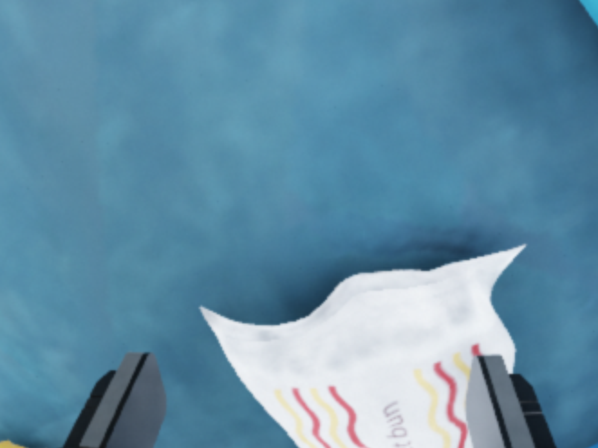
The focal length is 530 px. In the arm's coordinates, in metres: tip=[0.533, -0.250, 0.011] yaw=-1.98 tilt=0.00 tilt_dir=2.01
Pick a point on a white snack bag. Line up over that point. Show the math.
White snack bag: pixel (371, 362)
Going straight down, the gripper lands at: (315, 335)
Offset right in the picture ≈ 0.016 m
Offset up in the picture ≈ -0.003 m
Picture right, in the arm's axes = (cos(yaw), sin(yaw)) = (cos(-1.98), sin(-1.98)) = (-0.398, -0.917)
Picture up, in the arm's axes = (-sin(yaw), cos(yaw)) = (0.917, -0.398)
Move = offset right * picture right + offset up * picture up = 0.016 * (-0.398, -0.917) + (-0.003) * (0.917, -0.398) = (-0.009, -0.013) m
Target = tip + move = (0.533, -0.250) + (-0.009, -0.013) = (0.524, -0.263) m
Length of the move = sqrt((-0.009)^2 + (-0.013)^2) = 0.016 m
Lined up already (within 0.02 m)? 0.016 < 0.02, so yes
